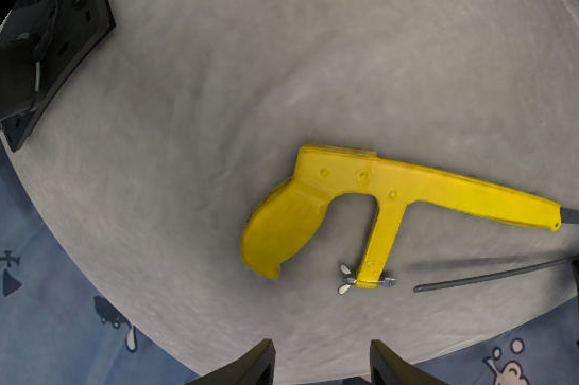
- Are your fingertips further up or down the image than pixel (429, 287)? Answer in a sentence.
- The fingertips are further down in the image.
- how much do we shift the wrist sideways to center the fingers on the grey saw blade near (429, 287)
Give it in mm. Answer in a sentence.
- The side-to-side move that centers the gripper on the grey saw blade near (429, 287) is 89 mm right.
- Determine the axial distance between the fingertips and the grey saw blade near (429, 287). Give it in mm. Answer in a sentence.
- Projected onto the approach axis, the distance from the fingertips to the grey saw blade near (429, 287) comes to 74 mm.
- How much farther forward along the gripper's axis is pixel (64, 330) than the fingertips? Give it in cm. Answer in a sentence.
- Measured along the approach axis, the fingertips are short of pixel (64, 330) by 4.0 cm.
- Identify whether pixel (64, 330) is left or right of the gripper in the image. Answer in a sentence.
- The lateral correction needed for pixel (64, 330) is to the left.
